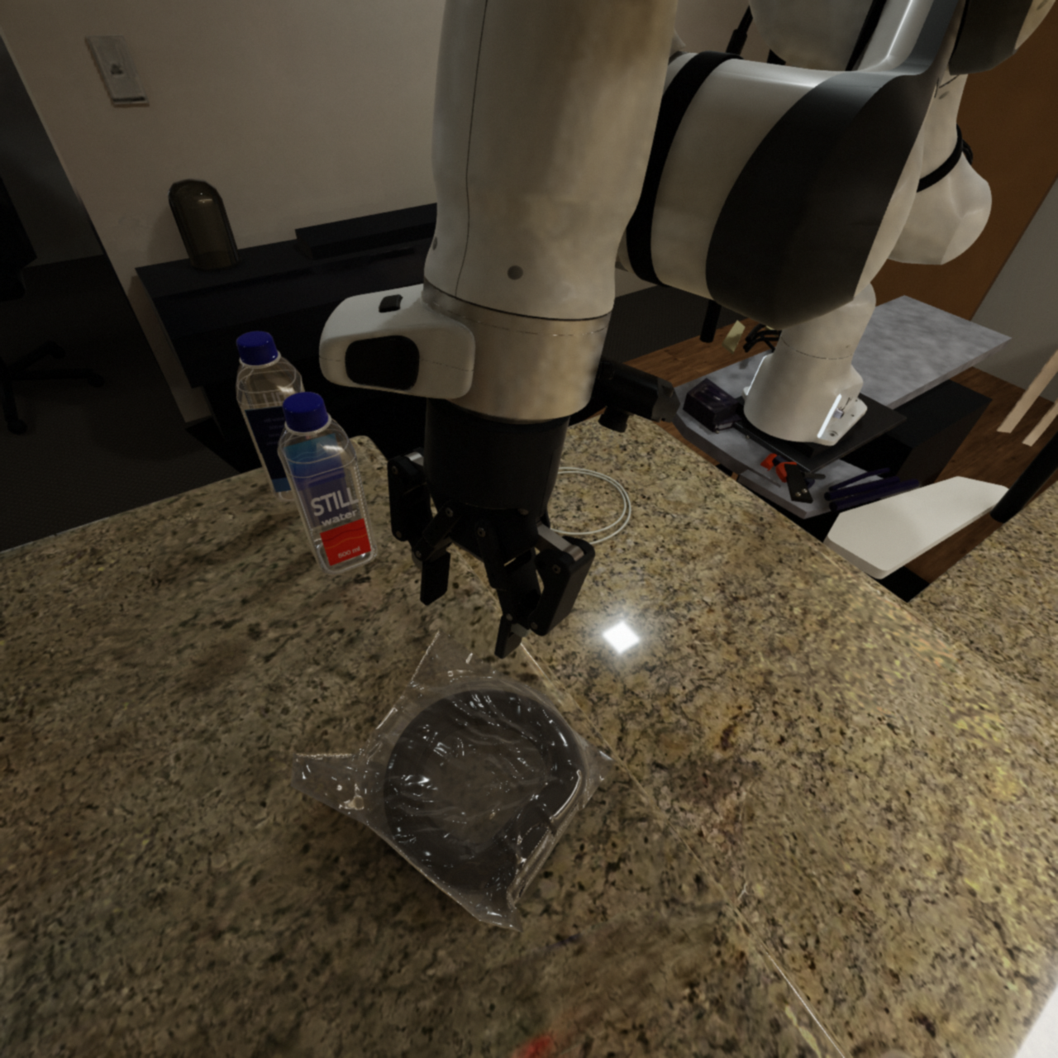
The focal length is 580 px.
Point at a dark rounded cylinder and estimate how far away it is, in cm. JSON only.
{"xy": [206, 245], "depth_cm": 180.6}
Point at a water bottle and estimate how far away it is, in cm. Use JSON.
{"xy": [330, 531], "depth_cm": 51.5}
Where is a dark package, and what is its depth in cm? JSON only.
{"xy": [512, 773], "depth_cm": 39.7}
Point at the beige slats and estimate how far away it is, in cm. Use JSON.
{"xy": [1011, 422], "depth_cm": 79.0}
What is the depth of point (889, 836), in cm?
52.1
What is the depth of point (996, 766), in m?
0.570
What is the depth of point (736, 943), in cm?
36.4
